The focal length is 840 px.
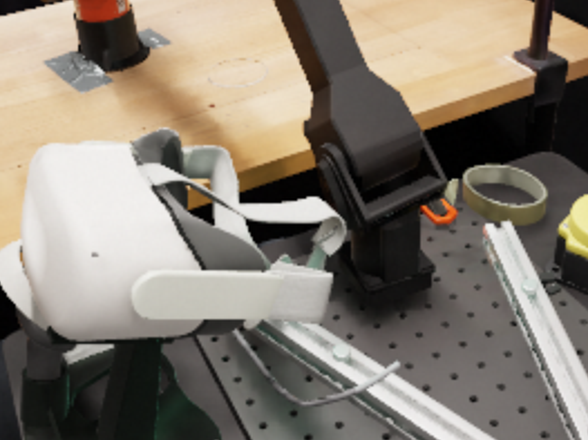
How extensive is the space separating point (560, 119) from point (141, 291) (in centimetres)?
109.6

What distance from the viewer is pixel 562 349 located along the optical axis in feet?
2.13

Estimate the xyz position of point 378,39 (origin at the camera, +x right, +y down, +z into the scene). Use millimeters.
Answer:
(117, -250, 1145)

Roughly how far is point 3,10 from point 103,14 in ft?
1.73

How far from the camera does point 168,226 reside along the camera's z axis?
518 millimetres

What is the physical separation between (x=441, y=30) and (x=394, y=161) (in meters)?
0.56

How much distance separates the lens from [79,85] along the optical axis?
1086 mm

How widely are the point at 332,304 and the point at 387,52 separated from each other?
1.595 feet

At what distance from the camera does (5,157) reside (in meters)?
0.96

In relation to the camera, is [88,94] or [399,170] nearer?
[399,170]

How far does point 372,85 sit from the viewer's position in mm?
657

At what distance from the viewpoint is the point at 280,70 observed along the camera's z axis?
3.570ft

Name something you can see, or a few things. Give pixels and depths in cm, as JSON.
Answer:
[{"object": "black holder", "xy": [108, 54], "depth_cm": 110.7}, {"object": "white vr headset", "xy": [135, 280], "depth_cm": 49.9}]

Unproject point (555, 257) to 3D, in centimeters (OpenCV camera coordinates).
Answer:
(23.8, 3.4, 76.7)

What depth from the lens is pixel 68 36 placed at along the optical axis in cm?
121.2

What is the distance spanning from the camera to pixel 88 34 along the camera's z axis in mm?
1095

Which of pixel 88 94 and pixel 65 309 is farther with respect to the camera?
pixel 88 94
